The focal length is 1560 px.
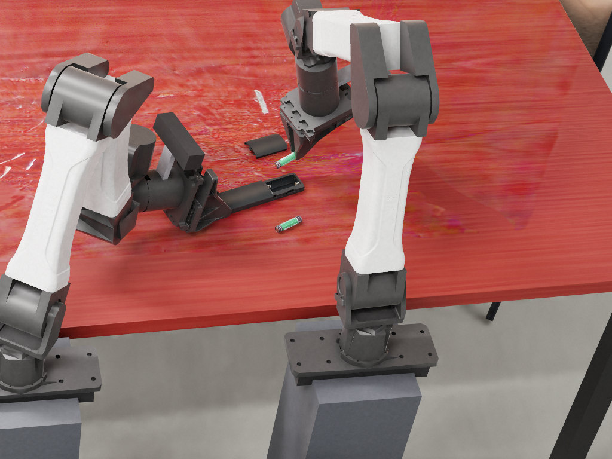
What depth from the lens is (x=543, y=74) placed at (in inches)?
101.25

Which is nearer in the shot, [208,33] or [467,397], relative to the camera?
[208,33]

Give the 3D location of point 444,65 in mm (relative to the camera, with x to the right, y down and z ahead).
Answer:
(226, -268, 2548)

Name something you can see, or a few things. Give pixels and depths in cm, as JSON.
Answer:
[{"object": "black remote control", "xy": [287, 186], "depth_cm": 228.2}, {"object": "black battery cover", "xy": [265, 145], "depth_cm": 233.1}]

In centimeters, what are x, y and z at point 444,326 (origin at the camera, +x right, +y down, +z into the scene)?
(28.1, 19.5, 315.6)

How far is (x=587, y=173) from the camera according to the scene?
241.1cm

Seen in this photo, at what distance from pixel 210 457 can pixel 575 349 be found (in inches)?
31.92

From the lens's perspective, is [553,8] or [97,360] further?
[553,8]

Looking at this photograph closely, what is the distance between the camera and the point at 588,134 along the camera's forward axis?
2479 mm

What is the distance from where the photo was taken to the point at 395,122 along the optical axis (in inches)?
72.69

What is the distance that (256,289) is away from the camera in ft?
6.995

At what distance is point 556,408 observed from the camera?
9.991 ft

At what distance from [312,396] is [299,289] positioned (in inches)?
6.82

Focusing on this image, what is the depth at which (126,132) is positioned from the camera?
1.929m

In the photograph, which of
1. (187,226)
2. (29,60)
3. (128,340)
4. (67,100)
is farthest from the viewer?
(128,340)

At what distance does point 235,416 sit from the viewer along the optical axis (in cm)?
291.1

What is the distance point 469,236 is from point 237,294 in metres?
0.371

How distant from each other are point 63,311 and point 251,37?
30.95 inches
